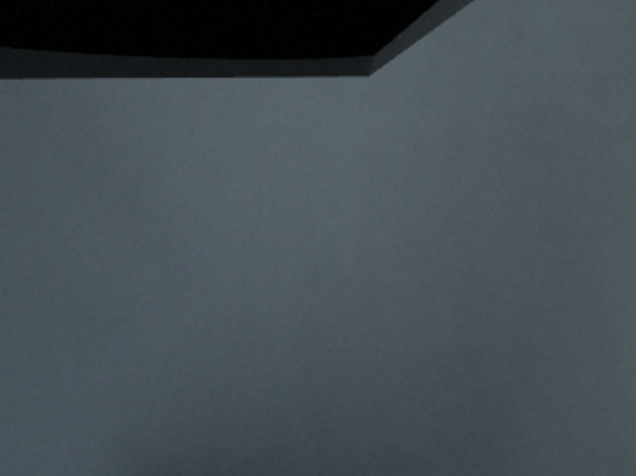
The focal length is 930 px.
The 3D distance between the point at (609, 111) and the point at (49, 245) comes to 4.5 inches.
The 3D distance between the point at (131, 292) and the point at (307, 160) comes to 1.7 inches.
The 3D distance between the point at (484, 332) and the point at (232, 386) comes to 2.0 inches.
